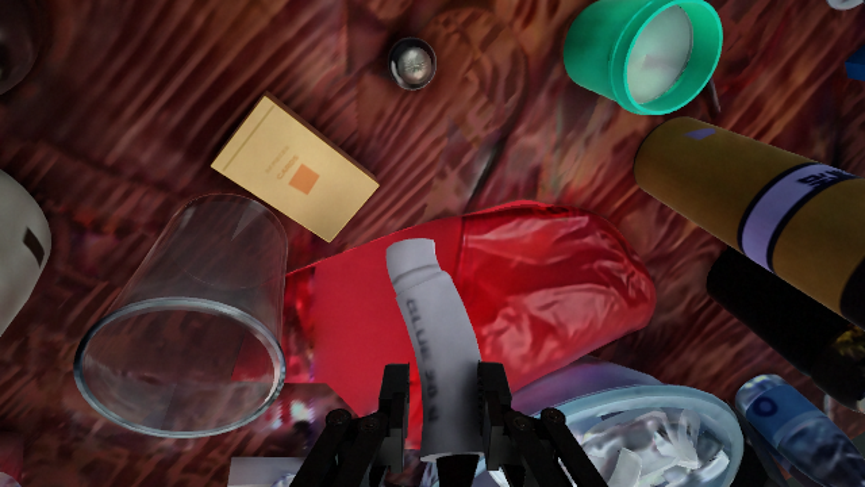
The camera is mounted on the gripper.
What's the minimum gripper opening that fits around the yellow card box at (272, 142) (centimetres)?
5.6
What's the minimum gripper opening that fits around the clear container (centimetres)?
8.9
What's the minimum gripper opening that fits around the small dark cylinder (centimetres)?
3.0
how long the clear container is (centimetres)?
13.8
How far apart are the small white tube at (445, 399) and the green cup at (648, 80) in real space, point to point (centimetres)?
23.0
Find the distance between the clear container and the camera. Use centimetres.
25.5
